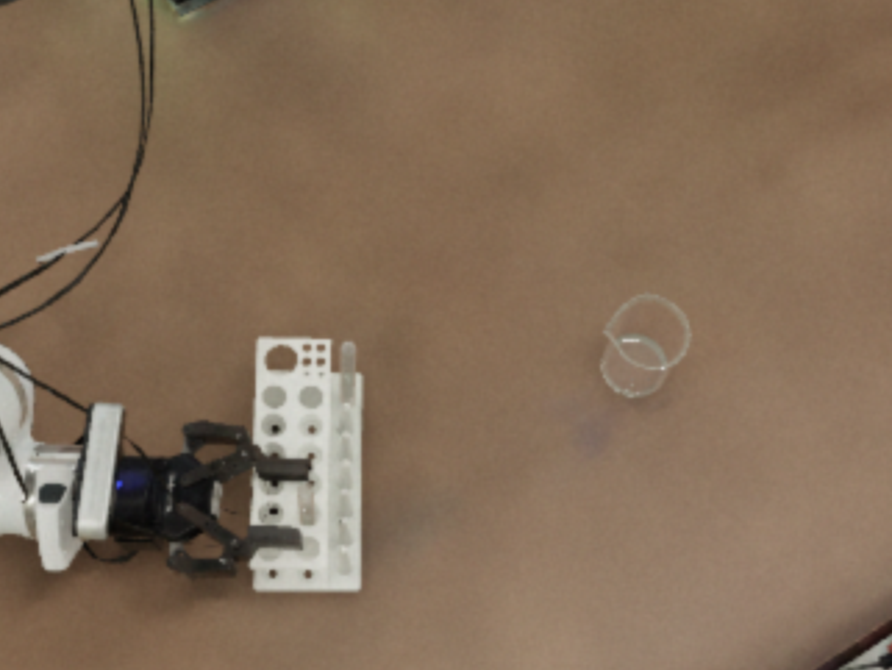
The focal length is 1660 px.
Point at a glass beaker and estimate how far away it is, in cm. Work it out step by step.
Position in the image: (637, 351)
Opposite edges: (611, 322), (671, 367)
Apparent size = √((671 − 611)² + (367 − 322)²) = 75 px
Real size ≈ 7.5 cm
Depth = focal length × real size / apparent size = 1660 × 7.5 / 75 = 166.0 cm
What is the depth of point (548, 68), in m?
1.795
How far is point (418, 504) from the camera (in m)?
1.638
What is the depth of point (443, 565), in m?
1.622
